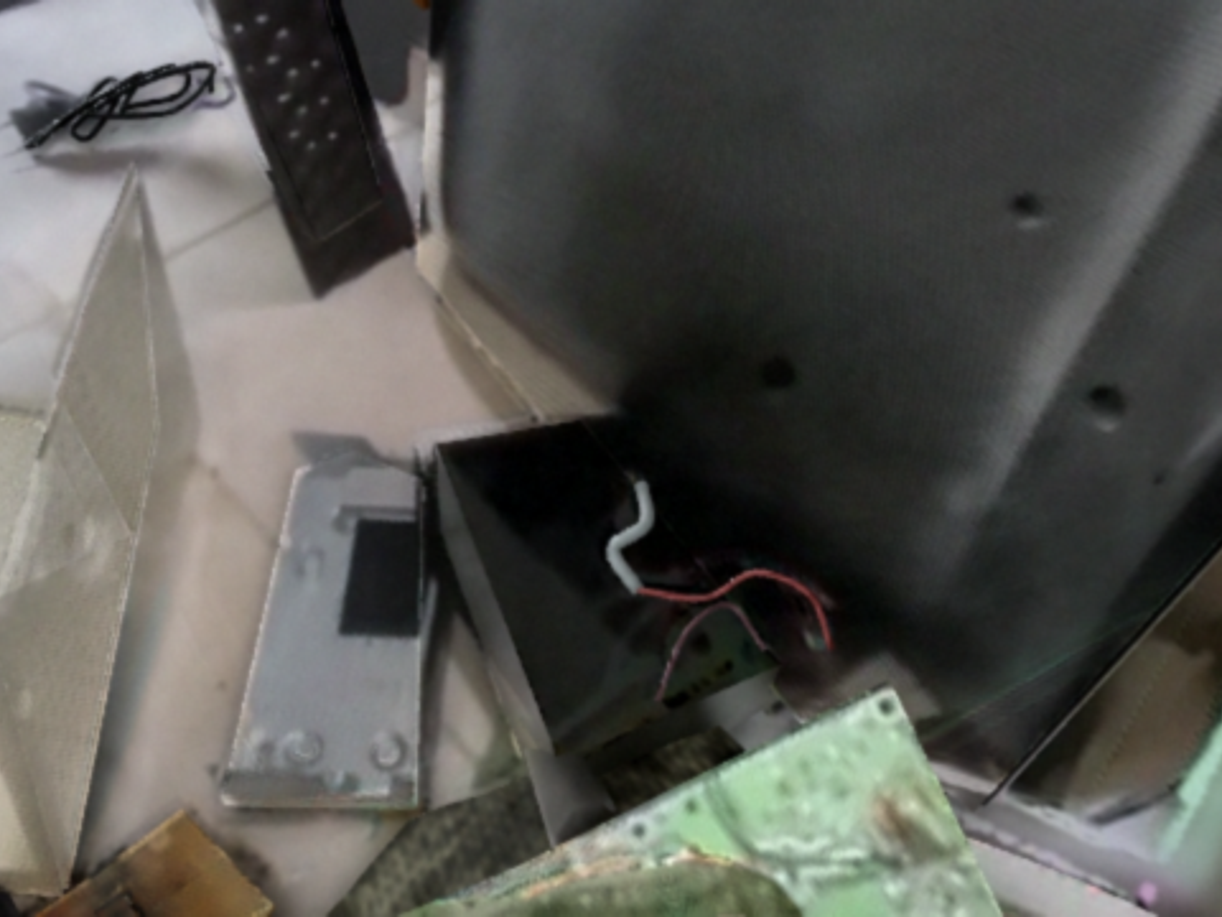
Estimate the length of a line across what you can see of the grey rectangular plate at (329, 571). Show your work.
Real size ≈ 7.2 cm
Edges: (259, 626), (420, 630)
Size in pixels = √((420 − 259)² + (630 − 626)²) = 161 px
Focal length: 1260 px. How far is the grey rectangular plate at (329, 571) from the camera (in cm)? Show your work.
Depth = focal length × real size / size in pixels = 1260 × 7.2 / 161 = 56.3 cm
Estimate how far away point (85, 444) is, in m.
0.565
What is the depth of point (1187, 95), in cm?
31.4
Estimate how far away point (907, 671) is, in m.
0.490
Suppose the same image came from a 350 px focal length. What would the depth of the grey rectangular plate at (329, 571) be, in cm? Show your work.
Depth = focal length × real size / size in pixels = 350 × 7.2 / 161 = 15.7 cm
